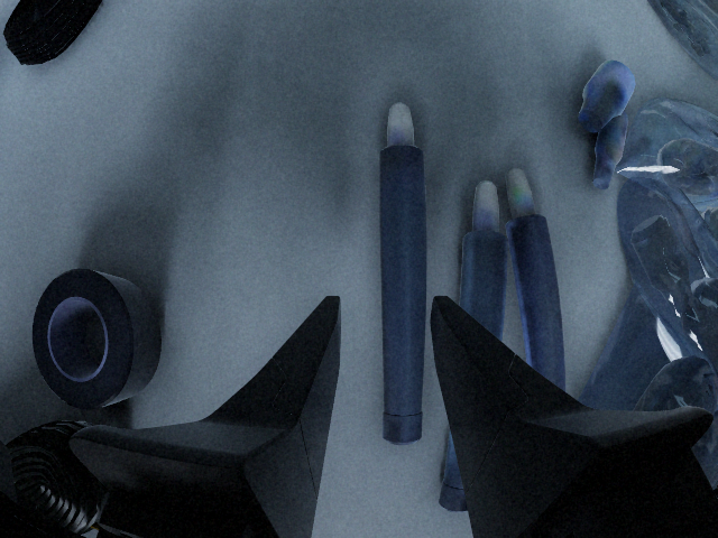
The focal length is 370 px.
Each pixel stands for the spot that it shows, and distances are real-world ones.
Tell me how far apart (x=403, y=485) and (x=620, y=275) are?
0.437 ft

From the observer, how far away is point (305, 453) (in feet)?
0.21

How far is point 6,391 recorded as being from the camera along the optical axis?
0.360 feet

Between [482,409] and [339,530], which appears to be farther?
[339,530]

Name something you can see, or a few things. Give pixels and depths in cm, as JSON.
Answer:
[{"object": "dark blue pen", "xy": [403, 309], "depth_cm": 11.6}, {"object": "clear bag", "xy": [684, 33], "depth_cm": 17.1}]

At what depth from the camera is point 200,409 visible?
120 millimetres

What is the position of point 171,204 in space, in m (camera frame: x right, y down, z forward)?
(-0.073, -0.025, 0.130)

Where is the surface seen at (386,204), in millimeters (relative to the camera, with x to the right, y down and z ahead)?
(9, -22, 123)

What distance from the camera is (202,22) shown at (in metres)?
0.14

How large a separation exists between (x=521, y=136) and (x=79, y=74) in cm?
22.4

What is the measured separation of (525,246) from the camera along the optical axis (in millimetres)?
124

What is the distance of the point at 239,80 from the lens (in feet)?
0.46

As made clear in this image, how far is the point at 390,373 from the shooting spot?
4.56 inches

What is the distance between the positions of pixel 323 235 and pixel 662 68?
266 mm

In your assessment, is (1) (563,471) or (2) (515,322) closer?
(1) (563,471)

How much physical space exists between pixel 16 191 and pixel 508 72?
9.91 inches

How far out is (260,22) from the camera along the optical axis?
0.478 ft

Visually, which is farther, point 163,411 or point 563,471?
point 163,411
